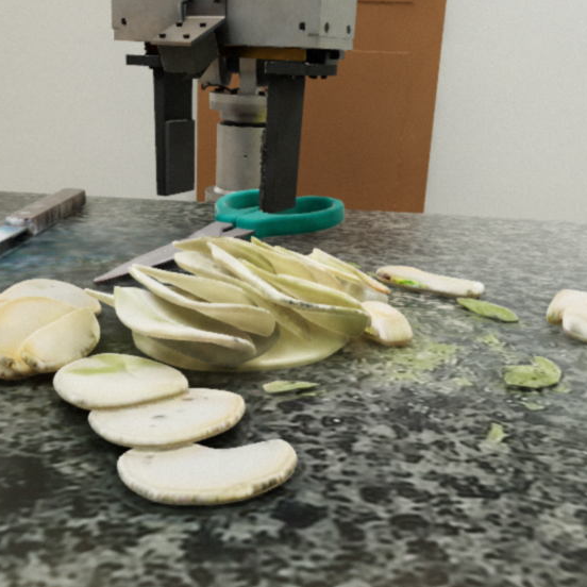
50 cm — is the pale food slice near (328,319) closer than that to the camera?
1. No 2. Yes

2. Yes

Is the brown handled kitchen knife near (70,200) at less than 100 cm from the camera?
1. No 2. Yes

2. Yes

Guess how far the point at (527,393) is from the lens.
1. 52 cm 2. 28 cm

2. 28 cm

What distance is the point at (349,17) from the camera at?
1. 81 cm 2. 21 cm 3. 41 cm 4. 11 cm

3. 41 cm

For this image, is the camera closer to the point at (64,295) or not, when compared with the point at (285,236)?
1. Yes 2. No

1. Yes

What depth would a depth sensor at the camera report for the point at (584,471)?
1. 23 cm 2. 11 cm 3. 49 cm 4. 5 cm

1. 23 cm

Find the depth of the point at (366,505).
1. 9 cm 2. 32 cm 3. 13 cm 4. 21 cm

4. 21 cm

